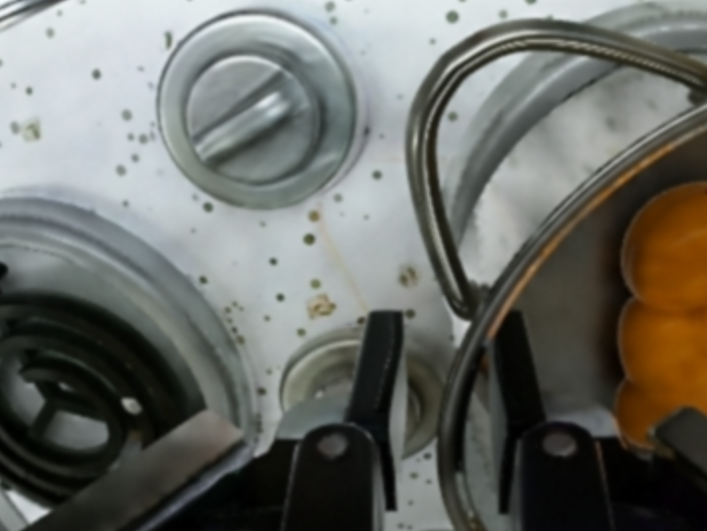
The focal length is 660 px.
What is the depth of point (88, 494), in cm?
7.2
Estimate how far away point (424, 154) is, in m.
0.090
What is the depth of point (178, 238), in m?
0.178
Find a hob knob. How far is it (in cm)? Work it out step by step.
Pixel: (258, 100)
Edges: (205, 162), (298, 70)
Size in the image = √((298 - 205)² + (162 - 70)²) = 131 px
Real size ≈ 3.1 cm
Distance = focal length · real size / size in the image = 660 · 3.1 / 131 = 15.6 cm
